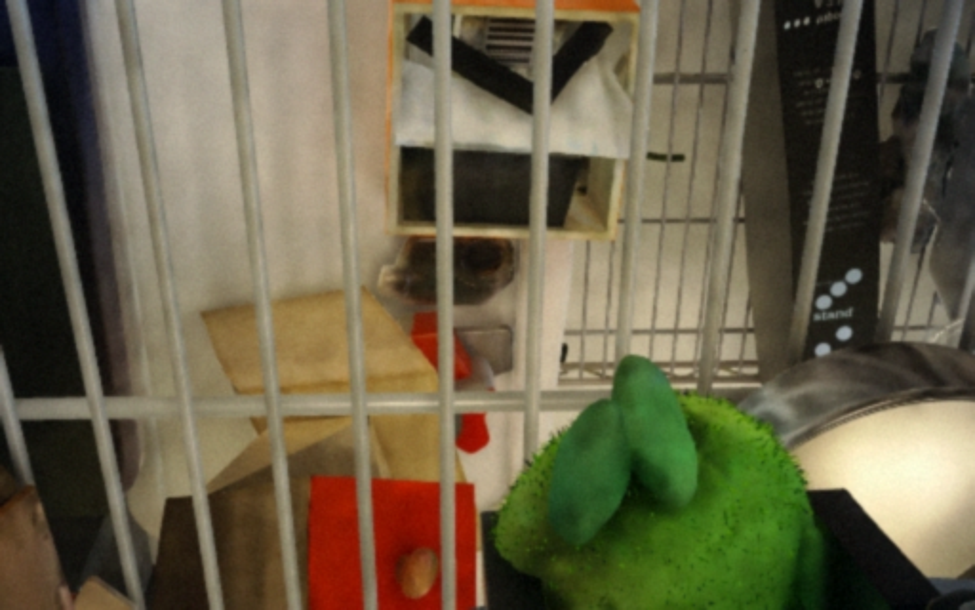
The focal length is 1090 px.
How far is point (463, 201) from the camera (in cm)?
62.5
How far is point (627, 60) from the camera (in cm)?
58.1
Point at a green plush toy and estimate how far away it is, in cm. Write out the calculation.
Position in the image: (699, 506)
Edges: (514, 482), (806, 482)
Apparent span = 806 - 514 = 292 px
Actual span ~ 4.0 cm
Distance = focal length * actual span / apparent span = 1090 * 4.0 / 292 = 14.9 cm
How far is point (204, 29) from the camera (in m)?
0.632
